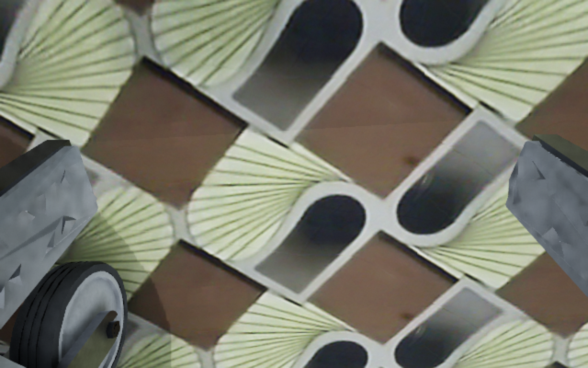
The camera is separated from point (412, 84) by 0.441m.
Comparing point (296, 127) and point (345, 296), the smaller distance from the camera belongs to point (296, 127).
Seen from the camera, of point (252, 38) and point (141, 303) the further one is point (141, 303).
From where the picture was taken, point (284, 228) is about 0.507m away.
